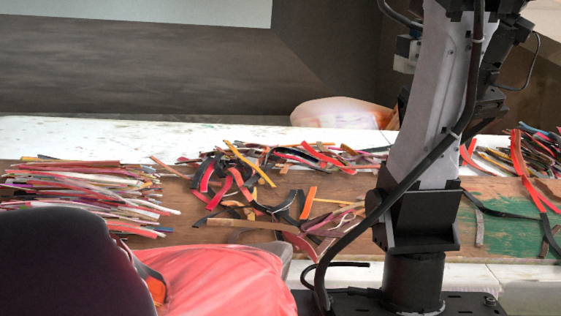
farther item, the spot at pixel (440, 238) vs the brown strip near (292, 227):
the brown strip near (292, 227)
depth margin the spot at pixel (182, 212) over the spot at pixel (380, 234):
282 millimeters
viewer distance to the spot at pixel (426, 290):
1157 millimeters
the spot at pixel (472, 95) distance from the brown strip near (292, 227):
362 millimeters
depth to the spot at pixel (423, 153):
1120 millimeters
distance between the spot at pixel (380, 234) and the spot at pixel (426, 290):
73 millimeters
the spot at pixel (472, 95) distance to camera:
1083 millimeters
